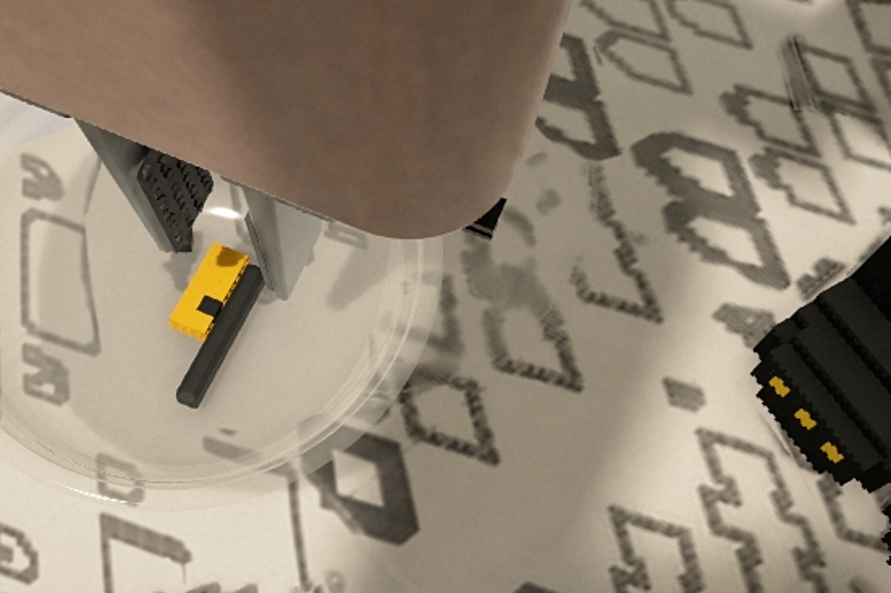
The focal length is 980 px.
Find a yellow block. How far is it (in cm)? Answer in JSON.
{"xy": [202, 288], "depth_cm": 32.5}
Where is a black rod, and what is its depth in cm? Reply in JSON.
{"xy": [228, 332], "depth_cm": 31.9}
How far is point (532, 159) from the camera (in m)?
0.366
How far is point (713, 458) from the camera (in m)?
0.319
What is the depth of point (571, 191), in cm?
36.1
